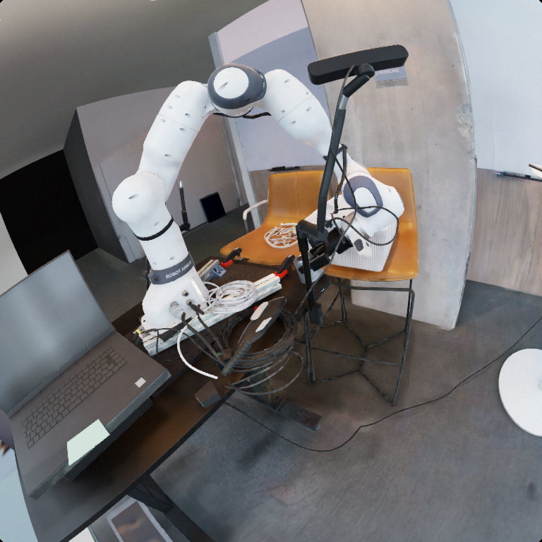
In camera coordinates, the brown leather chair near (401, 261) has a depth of 84.3cm.
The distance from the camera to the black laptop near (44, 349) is 43.9cm.
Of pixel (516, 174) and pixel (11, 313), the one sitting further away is pixel (516, 174).
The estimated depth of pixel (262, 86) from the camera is 45.3cm.
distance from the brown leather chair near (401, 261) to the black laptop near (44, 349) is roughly 109.5cm
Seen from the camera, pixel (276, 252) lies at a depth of 116.9cm.
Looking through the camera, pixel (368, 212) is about 61.0cm away.
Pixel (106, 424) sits 33.6cm from the camera.
